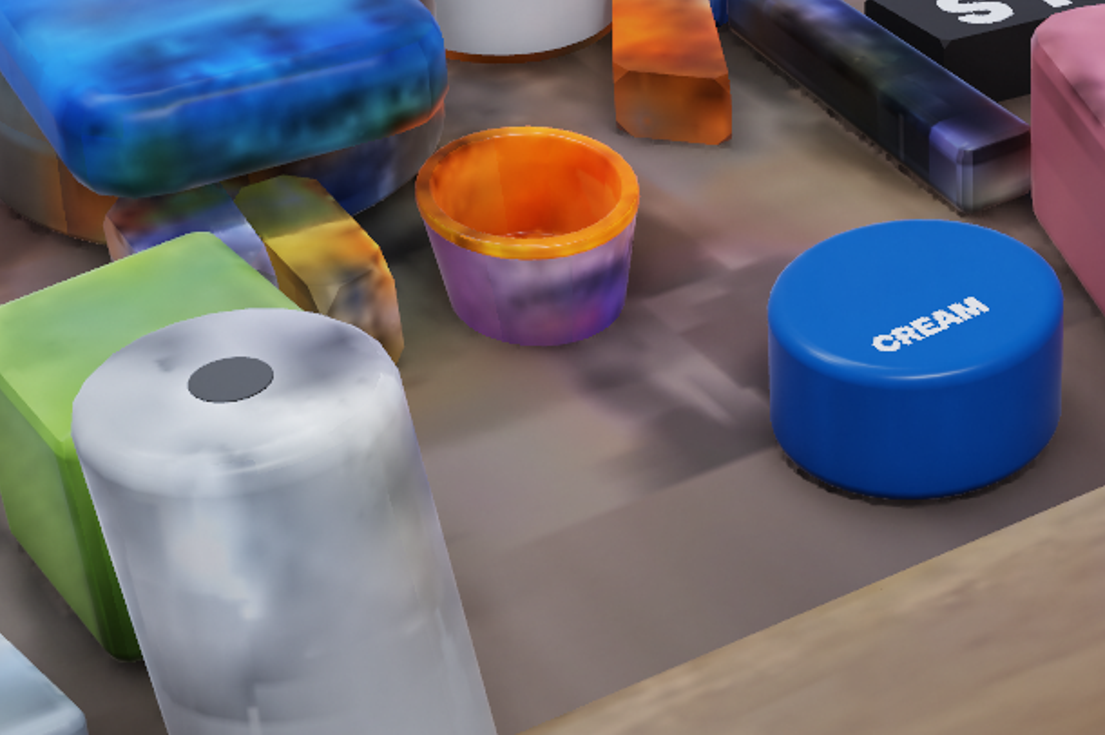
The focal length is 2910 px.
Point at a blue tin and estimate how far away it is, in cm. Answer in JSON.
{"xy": [915, 393], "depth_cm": 55.1}
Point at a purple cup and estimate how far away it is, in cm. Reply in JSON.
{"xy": [475, 292], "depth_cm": 61.7}
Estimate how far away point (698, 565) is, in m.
0.55
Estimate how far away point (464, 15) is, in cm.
73.7
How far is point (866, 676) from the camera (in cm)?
33.4
